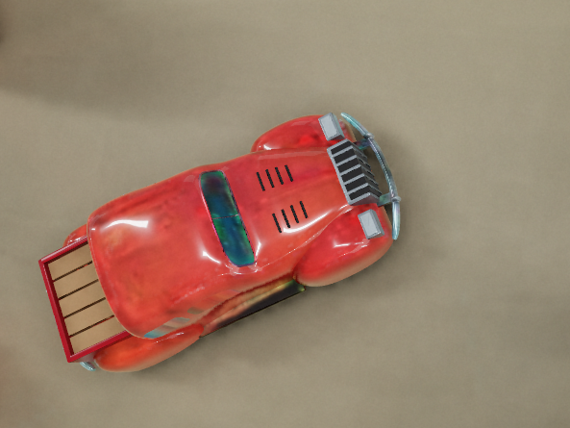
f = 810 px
For the surface at (140, 63) and the red toy car near (293, 214), how much farther from the camera is the first?
[A] 6.1 cm
[B] 3.9 cm
=> A
For the surface at (140, 55) and the surface at (418, 259), how much farther from the camera is the first?
[A] 2.2 cm
[B] 4.7 cm
=> B
What's the camera's distance to the surface at (403, 86)?
[A] 12.1 cm
[B] 25.5 cm
=> B
Okay, the surface at (526, 198) versus the surface at (105, 380): which one's closer to the camera?
[A] the surface at (526, 198)
[B] the surface at (105, 380)
=> A
depth from camera for the surface at (334, 326)
[A] 37.9 cm
[B] 25.2 cm
=> B
Please determine how far apart the red toy car near (293, 214) and the surface at (418, 259) are.
[A] 4.3 cm
[B] 6.5 cm
=> A
Work out how far the surface at (140, 55) is from the surface at (526, 198).
[A] 14.4 cm
[B] 25.6 cm
=> A
